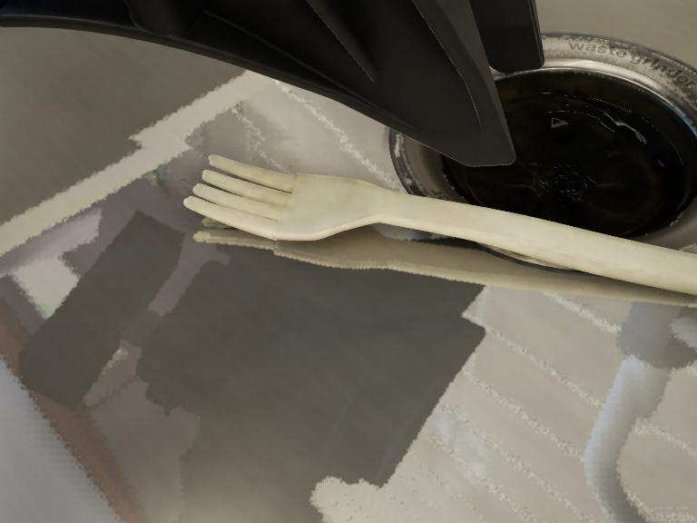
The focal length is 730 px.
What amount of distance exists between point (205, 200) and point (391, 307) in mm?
68

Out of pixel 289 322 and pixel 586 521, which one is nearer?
pixel 586 521

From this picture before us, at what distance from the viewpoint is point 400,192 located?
0.709ft

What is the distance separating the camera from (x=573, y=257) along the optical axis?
0.613ft

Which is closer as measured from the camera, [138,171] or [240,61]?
[240,61]

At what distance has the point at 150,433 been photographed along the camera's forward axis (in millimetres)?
167

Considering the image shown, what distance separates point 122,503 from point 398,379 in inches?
2.64

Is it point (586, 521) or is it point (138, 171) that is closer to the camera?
point (586, 521)

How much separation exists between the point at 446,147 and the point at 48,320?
0.111m

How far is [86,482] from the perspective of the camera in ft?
0.523

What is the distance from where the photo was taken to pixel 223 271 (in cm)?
19.8

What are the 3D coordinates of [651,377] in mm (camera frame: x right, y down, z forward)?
(71, 27, 171)

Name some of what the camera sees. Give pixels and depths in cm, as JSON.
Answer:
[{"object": "cream fork", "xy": [340, 212], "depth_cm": 20.1}]

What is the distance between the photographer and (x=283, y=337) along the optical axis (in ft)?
0.601

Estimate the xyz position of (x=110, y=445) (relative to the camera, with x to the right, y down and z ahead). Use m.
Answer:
(-0.054, 0.042, 0.165)

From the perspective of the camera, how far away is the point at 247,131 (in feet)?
0.778

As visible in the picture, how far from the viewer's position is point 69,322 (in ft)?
0.619

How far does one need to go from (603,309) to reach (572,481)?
0.160ft
